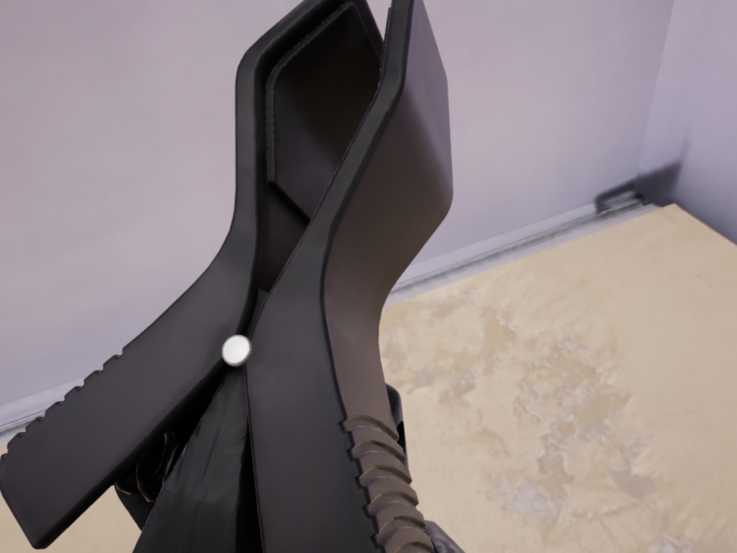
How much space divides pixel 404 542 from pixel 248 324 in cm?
3.0

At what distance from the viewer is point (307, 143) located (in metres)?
0.10

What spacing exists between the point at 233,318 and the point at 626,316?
38.3cm

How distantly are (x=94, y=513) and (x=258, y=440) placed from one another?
301mm

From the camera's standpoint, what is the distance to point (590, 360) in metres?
0.40

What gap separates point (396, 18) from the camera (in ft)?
0.29

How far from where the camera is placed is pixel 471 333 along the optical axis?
0.42 metres

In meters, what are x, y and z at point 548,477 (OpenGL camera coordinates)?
(0.084, -0.094, -0.348)

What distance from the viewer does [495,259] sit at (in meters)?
0.51

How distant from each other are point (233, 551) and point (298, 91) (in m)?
0.06

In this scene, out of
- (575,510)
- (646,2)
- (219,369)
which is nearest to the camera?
(219,369)

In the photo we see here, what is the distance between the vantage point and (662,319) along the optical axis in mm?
427

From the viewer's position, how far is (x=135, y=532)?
0.33 meters

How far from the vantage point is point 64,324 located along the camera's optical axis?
0.41 meters

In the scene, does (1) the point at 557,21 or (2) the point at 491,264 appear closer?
(1) the point at 557,21

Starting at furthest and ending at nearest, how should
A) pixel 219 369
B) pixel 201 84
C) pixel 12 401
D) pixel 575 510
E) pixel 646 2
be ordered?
pixel 646 2, pixel 12 401, pixel 201 84, pixel 575 510, pixel 219 369

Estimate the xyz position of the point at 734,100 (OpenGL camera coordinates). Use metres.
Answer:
(0.226, 0.109, -0.455)

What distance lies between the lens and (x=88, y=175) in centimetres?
36.4

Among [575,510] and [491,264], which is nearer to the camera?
[575,510]

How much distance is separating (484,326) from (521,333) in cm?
2.1

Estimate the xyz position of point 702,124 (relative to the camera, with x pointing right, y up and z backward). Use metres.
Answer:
(0.219, 0.099, -0.482)

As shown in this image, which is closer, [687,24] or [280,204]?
[280,204]

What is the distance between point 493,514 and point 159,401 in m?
0.28
